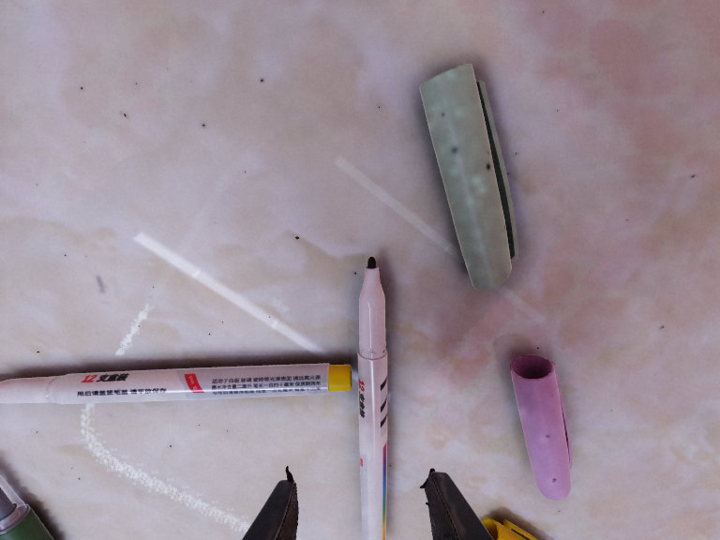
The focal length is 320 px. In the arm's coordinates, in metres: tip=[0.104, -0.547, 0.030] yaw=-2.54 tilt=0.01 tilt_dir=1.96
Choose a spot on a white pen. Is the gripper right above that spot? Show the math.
White pen: at (373, 308)
Going straight down, the gripper lands at: (362, 426)
Gap right in the image: about 0.004 m
Gap up in the image: about 0.046 m
Image right, in the arm's axes = (cos(yaw), sin(yaw)) = (cos(-2.54), sin(-2.54)) = (-0.824, -0.566)
Image up, in the arm's axes = (-sin(yaw), cos(yaw)) = (0.566, -0.824)
Move = gap right * image right + gap up * image up = 0.004 * (-0.824, -0.566) + 0.046 * (0.566, -0.824) = (0.023, -0.040) m
Goal = tip + move = (0.104, -0.547) + (0.023, -0.040) = (0.127, -0.587) m
Distance to move = sqrt(0.023^2 + (-0.040)^2) = 0.046 m
Lined up (within 0.02 m)? 0.046 >= 0.02, so no
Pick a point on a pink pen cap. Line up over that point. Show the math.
Pink pen cap: at (555, 484)
Going straight down, the gripper lands at: (362, 426)
Gap right in the image: about 0.069 m
Gap up in the image: about -0.023 m
Image right, in the arm's axes = (cos(yaw), sin(yaw)) = (cos(-2.54), sin(-2.54)) = (-0.824, -0.566)
Image up, in the arm's axes = (-sin(yaw), cos(yaw)) = (0.566, -0.824)
Move = gap right * image right + gap up * image up = 0.069 * (-0.824, -0.566) + (-0.023) * (0.566, -0.824) = (-0.070, -0.020) m
Goal = tip + move = (0.104, -0.547) + (-0.070, -0.020) = (0.034, -0.567) m
Distance to move = sqrt((-0.070)^2 + (-0.020)^2) = 0.073 m
Lined up to begin with (within 0.02 m)? 0.073 >= 0.02, so no
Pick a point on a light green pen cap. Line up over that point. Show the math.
Light green pen cap: at (491, 219)
Going straight down, the gripper lands at: (362, 426)
Gap right in the image: about 0.035 m
Gap up in the image: about 0.073 m
Image right, in the arm's axes = (cos(yaw), sin(yaw)) = (cos(-2.54), sin(-2.54)) = (-0.824, -0.566)
Image up, in the arm's axes = (-sin(yaw), cos(yaw)) = (0.566, -0.824)
Move = gap right * image right + gap up * image up = 0.035 * (-0.824, -0.566) + 0.073 * (0.566, -0.824) = (0.012, -0.080) m
Goal = tip + move = (0.104, -0.547) + (0.012, -0.080) = (0.116, -0.627) m
Distance to move = sqrt(0.012^2 + (-0.080)^2) = 0.081 m
Lined up to begin with (within 0.02 m)? 0.081 >= 0.02, so no
